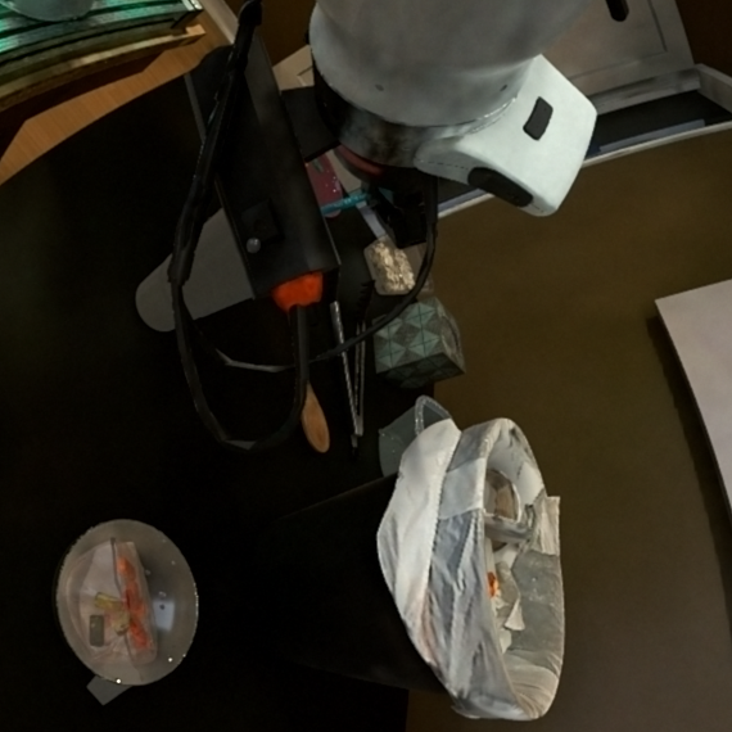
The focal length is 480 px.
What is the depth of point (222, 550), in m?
0.447
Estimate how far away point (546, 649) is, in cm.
45.2
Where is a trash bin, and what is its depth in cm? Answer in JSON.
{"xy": [367, 581], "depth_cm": 36.5}
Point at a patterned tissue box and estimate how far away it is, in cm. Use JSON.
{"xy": [418, 356], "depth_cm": 80.8}
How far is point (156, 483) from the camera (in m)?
0.396
